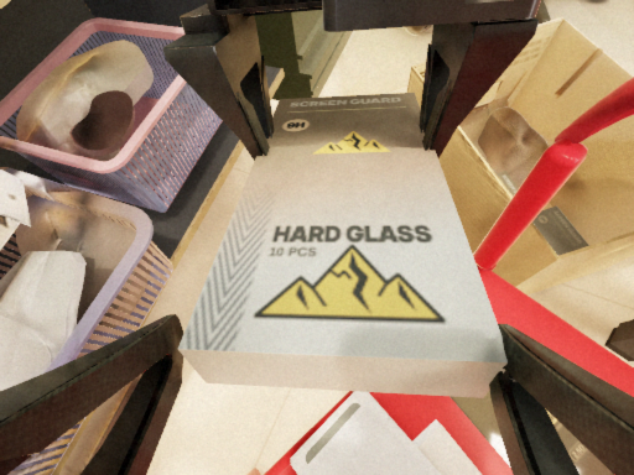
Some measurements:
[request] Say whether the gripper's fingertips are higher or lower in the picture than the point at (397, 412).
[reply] higher
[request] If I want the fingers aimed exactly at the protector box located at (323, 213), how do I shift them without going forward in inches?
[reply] left: 0.2 inches / up: 0.8 inches
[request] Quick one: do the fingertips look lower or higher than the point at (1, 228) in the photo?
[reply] lower
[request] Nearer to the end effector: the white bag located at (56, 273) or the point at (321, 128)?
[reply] the point at (321, 128)
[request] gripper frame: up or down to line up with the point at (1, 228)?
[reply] down
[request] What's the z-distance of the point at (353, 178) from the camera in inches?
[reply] around 5.8 inches
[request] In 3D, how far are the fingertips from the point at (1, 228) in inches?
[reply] around 15.0 inches
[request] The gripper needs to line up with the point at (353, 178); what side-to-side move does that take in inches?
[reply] right: 0.3 inches
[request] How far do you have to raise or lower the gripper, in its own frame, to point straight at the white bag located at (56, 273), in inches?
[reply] down: 4.8 inches
